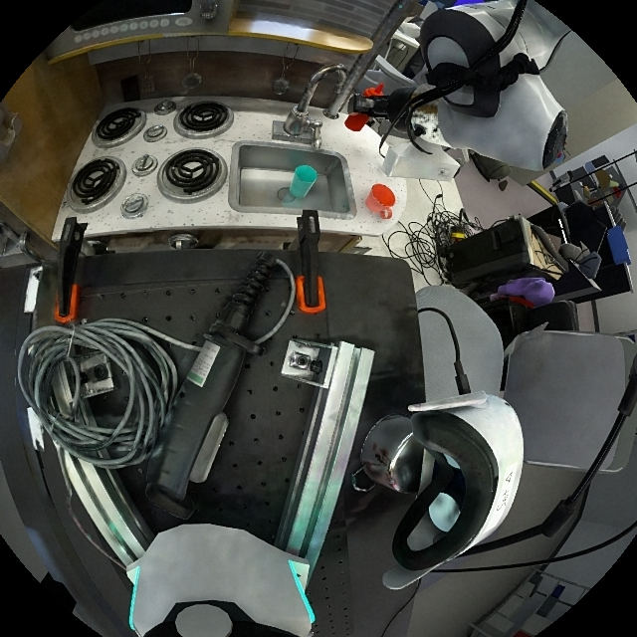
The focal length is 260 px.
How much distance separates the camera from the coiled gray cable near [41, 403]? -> 120 mm
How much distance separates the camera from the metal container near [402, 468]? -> 238 mm
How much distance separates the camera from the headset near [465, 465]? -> 158 mm
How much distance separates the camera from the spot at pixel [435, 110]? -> 209 mm
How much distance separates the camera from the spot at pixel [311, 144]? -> 500 mm
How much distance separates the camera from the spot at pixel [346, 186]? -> 507 mm
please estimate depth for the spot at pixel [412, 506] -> 227 mm
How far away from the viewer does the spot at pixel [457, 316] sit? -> 673 mm
